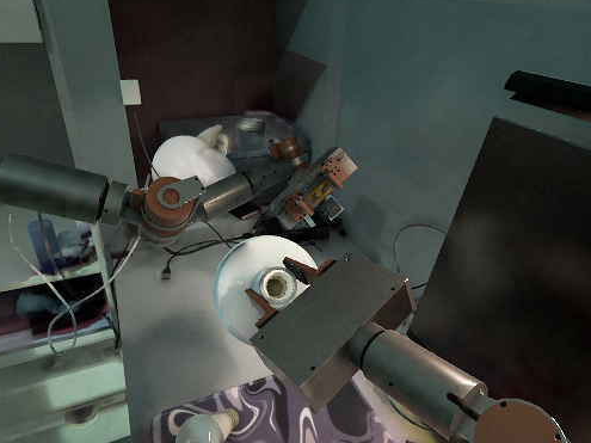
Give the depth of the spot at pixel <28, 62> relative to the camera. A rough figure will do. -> ~109 cm.
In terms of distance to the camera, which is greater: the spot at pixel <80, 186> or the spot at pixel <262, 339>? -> The spot at pixel <80, 186>.
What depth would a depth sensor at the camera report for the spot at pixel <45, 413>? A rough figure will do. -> ~107 cm.
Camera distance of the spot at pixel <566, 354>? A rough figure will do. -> ~39 cm.
